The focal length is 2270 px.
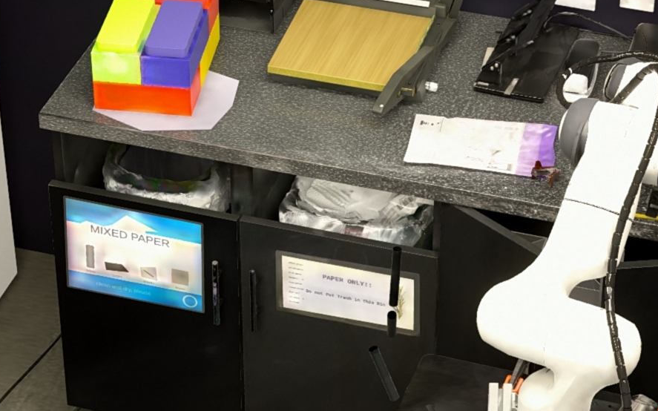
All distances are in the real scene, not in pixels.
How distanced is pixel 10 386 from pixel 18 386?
0.020 meters

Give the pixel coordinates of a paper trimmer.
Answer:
(403, 29)

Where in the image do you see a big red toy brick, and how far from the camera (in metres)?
[136,92], 4.393 metres

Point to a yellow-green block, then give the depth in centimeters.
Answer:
(113, 46), 434.9 centimeters

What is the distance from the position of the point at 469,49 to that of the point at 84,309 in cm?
95.8

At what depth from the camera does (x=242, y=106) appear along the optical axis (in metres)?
4.440

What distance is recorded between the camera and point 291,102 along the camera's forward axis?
14.606ft

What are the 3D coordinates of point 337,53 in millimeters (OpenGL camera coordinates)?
(18, 300, -4495)

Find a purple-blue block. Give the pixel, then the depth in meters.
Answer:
(176, 45), 4.338 meters

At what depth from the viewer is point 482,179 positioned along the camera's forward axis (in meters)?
4.237

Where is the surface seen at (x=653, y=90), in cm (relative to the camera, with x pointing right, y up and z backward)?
(50.4, 17.8, -353.2)

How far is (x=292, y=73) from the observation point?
445.5 centimetres

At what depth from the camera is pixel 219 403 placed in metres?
4.741

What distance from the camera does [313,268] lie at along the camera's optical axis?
14.594 ft

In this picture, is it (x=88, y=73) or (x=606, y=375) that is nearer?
(x=606, y=375)

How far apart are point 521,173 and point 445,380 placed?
1.641 feet

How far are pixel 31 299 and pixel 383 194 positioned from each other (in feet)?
3.864

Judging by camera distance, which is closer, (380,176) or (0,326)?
(380,176)

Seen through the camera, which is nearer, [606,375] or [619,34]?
[606,375]

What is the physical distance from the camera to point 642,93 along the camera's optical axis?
11.601 feet

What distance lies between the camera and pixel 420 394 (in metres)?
3.902
